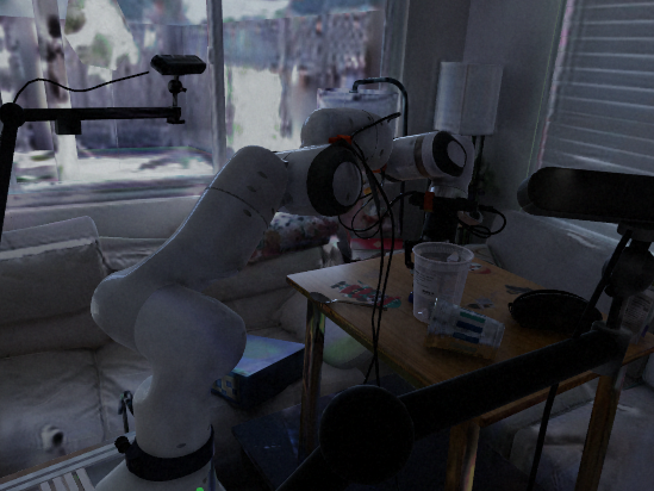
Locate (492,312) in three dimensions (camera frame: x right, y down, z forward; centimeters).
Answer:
(34.3, 13.9, 113.9)

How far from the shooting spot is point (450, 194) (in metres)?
1.207

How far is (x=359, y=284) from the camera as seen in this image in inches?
49.13

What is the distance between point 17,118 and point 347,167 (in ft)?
2.213

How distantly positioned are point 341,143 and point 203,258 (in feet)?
0.955

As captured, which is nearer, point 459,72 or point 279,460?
point 279,460

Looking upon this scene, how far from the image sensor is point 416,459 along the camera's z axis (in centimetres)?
147.7

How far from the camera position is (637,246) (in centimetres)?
38.6

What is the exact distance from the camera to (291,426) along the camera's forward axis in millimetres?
1587

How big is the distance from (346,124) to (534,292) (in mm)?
520

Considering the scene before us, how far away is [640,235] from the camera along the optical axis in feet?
1.220

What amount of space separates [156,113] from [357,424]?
1132 mm

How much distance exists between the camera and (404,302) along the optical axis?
1.169 m

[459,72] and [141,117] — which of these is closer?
[141,117]

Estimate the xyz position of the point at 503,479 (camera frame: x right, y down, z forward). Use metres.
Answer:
(0.463, 0.614, 1.419)

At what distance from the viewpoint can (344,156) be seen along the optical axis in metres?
0.863

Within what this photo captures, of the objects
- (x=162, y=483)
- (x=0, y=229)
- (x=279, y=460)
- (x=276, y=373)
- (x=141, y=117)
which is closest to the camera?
(x=162, y=483)
